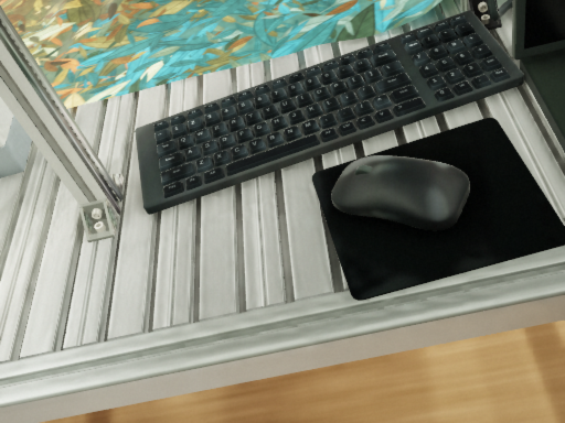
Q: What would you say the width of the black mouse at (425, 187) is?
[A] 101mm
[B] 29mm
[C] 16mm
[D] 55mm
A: D
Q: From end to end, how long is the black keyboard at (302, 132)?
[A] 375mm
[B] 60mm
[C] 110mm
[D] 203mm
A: A
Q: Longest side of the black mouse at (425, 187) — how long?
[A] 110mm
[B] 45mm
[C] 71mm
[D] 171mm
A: A
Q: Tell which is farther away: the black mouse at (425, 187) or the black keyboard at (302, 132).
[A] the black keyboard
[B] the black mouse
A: A
